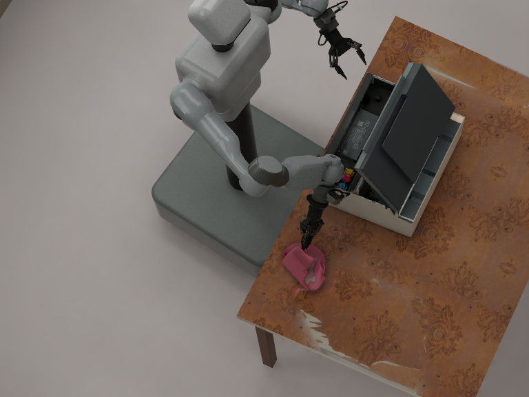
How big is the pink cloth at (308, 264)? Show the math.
Actual size ~ 18.3 cm
Endpoints: (290, 244), (323, 281)
Size in pixels = sqrt((323 - 290)**2 + (281 - 244)**2) = 50 px
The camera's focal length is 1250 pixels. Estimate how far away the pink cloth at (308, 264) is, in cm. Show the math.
Depth = focal length * actual size / size in pixels = 1250 * 18.3 / 50 = 457.5 cm
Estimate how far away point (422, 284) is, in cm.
432.0
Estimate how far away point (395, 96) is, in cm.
412.1
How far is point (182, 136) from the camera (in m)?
5.40
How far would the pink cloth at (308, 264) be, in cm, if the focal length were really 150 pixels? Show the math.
Depth = focal length * actual size / size in pixels = 150 * 18.3 / 50 = 54.9 cm
